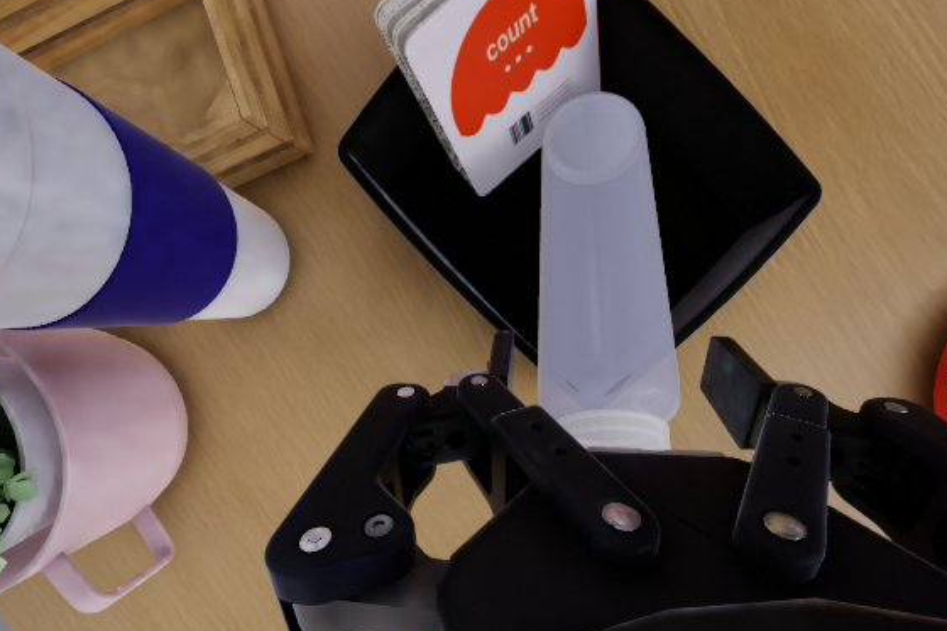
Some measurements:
2 cm of clearance, enough for the translucent squeeze bottle at 606,185?
nope
Find the depth of the translucent squeeze bottle at 606,185. [centimeters] Number only.
17.6
In three-dimensional space, how far apart are the translucent squeeze bottle at 606,185 and the wooden crate at 176,46 (centimeters)? Number only.
26.6
